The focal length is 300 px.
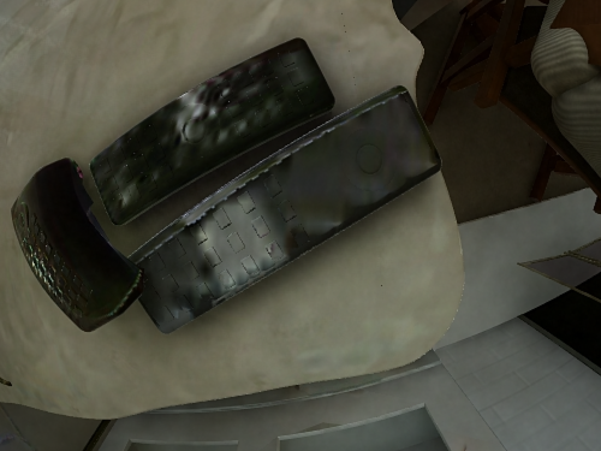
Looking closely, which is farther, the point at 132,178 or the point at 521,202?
the point at 521,202

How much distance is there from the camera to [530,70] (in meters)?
0.37

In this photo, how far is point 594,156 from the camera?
0.23 meters

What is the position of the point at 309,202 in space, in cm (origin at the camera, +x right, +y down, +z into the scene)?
(0.4, -1.0, 13.4)

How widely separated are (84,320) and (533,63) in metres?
0.49

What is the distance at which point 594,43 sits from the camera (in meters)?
0.15

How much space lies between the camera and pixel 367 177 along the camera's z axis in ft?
0.43

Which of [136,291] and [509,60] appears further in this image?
[509,60]

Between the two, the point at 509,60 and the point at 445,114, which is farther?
the point at 445,114

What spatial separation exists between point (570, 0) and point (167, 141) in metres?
0.44

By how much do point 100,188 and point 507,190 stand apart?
0.96 metres

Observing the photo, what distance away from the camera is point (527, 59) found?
329 millimetres

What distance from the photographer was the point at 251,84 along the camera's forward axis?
0.13m

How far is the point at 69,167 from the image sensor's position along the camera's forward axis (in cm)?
13.8

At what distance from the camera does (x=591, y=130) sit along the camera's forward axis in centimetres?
20.1

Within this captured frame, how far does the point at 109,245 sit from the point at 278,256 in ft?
0.28

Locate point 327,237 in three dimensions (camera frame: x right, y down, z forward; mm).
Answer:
(13, 6, 138)
